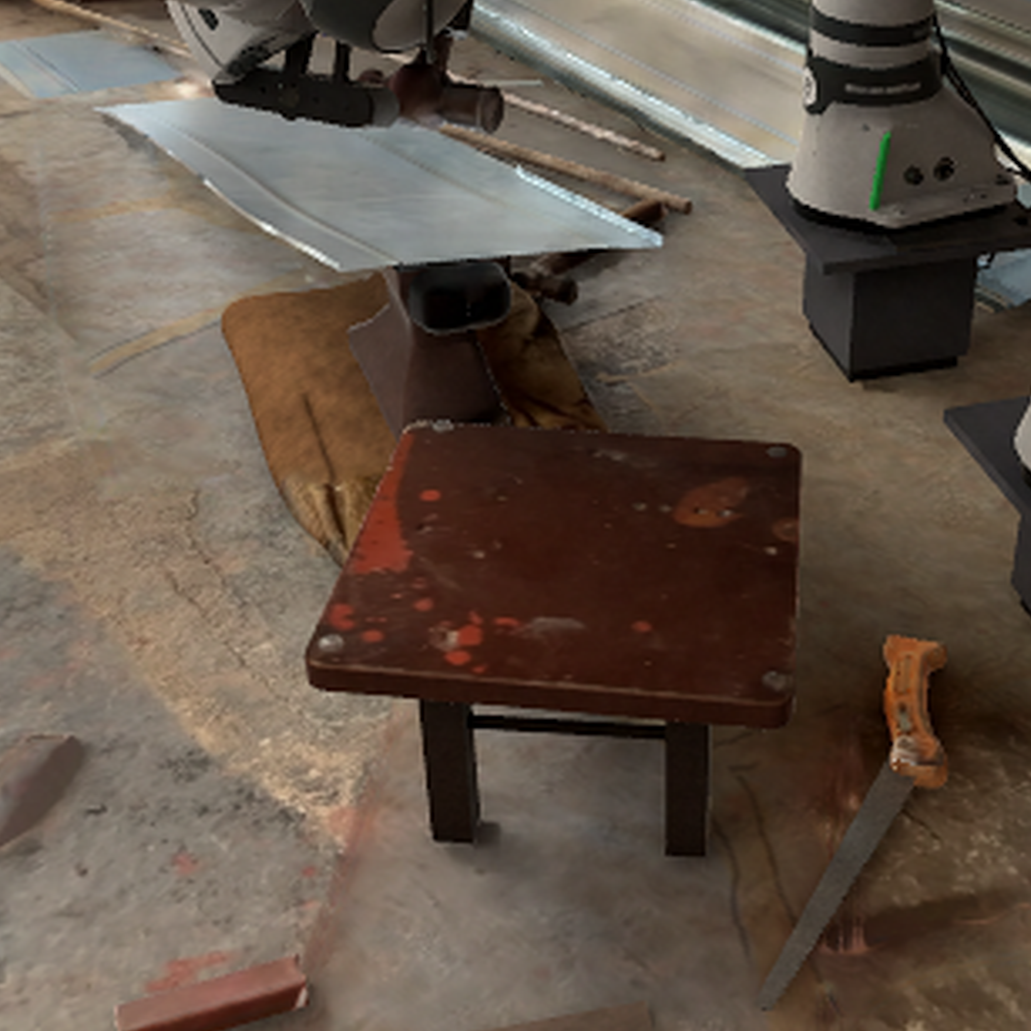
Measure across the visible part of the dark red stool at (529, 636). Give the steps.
Physical span ≈ 29.3 cm
Endpoints: (316, 623), (795, 653)
Span in the image = sqrt((795 - 316)^2 + (653 - 623)^2) = 480 px
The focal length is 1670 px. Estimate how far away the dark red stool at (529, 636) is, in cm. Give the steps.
Depth = focal length * physical span / span in the image = 1670 * 29.3 / 480 = 101.9 cm
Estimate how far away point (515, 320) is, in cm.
170.0
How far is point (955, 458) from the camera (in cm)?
158.1
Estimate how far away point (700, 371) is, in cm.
170.2
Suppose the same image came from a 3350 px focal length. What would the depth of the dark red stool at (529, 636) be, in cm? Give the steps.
Depth = focal length * physical span / span in the image = 3350 * 29.3 / 480 = 204.5 cm
